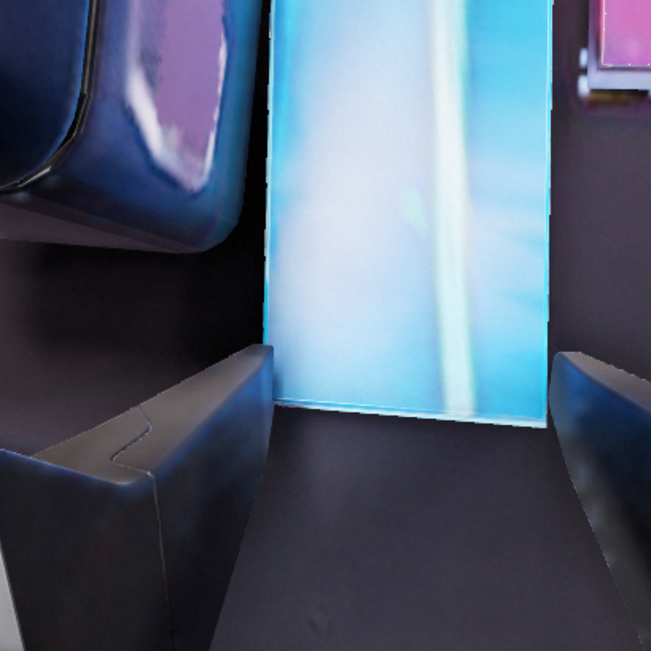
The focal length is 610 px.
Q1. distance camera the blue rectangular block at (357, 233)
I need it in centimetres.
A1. 10.9 centimeters from the camera.

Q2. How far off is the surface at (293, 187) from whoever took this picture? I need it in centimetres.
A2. About 11.0 centimeters.

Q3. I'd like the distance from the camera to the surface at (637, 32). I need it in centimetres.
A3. I'd say 10.3 centimeters.

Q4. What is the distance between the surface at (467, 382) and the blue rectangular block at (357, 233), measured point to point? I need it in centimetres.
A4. Somewhere around 3.3 centimeters.

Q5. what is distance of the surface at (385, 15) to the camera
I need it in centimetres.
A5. Roughly 11.1 centimeters.

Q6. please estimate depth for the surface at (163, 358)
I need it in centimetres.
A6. Its depth is about 12.2 centimeters.

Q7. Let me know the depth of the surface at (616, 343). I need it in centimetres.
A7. About 11.2 centimeters.

